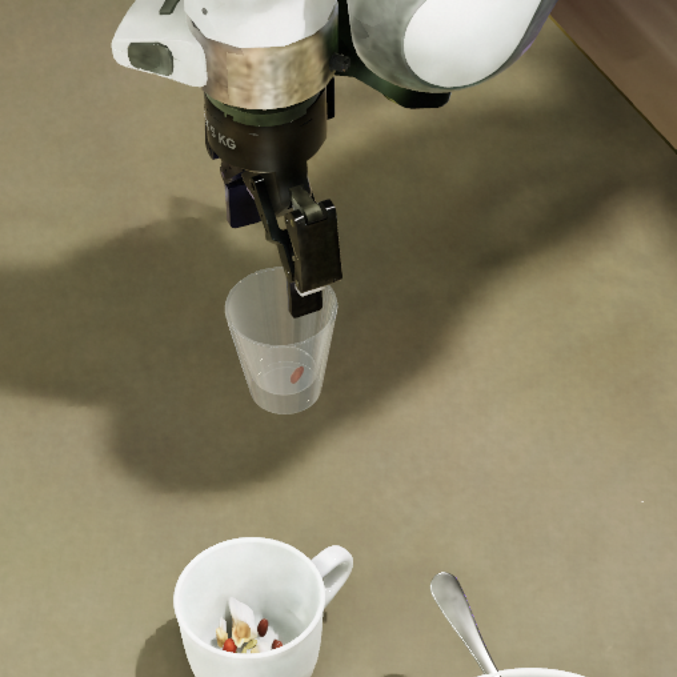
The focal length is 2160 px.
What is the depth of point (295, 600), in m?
1.35
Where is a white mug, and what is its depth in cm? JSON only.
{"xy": [279, 597], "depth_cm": 136.1}
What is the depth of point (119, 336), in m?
1.56
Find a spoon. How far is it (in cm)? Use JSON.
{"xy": [449, 600], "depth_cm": 126.7}
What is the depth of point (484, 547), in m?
1.41
